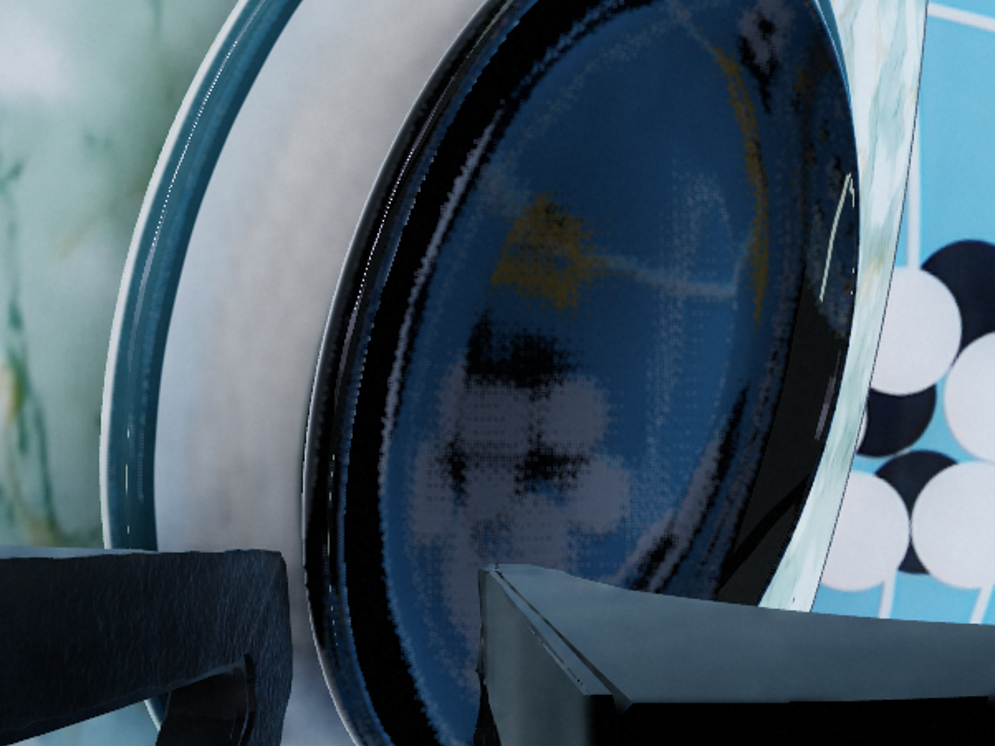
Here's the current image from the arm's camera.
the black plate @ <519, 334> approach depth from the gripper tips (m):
0.043
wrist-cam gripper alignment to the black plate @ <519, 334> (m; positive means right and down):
[+0.013, -0.023]
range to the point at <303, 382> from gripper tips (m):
0.030
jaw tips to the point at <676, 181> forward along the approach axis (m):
0.071
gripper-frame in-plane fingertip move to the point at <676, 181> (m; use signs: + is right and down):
[+0.041, -0.045]
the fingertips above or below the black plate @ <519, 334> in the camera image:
below
